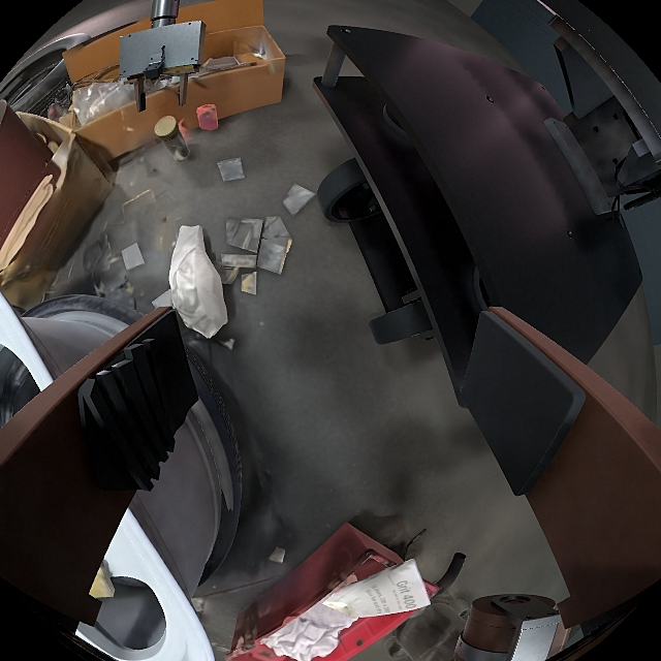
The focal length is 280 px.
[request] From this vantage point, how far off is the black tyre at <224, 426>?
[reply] 37.6cm
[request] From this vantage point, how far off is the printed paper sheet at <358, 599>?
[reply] 36.4cm
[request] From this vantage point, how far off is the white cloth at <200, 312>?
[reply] 39.9cm
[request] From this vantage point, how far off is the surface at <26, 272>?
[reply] 32.5cm
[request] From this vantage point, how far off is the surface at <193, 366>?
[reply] 38.6cm
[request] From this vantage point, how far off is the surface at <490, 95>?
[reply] 23.8cm
